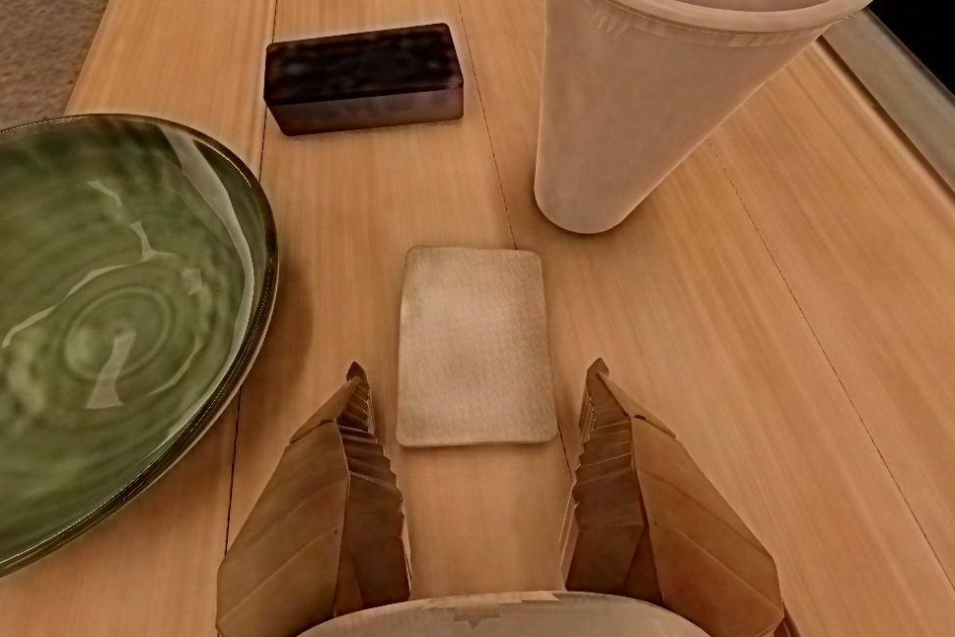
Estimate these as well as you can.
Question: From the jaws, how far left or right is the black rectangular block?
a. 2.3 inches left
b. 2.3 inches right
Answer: a.

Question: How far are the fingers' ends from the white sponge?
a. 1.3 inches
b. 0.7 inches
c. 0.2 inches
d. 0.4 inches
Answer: a.

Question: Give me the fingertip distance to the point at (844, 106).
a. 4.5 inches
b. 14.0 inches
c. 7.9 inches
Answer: b.

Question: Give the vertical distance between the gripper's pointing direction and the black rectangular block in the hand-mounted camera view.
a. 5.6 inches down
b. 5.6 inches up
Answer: b.

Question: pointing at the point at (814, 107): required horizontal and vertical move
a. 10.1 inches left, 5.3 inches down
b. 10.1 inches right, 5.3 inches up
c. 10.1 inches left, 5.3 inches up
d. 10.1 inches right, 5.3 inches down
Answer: b.

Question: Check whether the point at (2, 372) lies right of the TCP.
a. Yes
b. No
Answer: b.

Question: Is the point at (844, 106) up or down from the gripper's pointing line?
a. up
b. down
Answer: a.

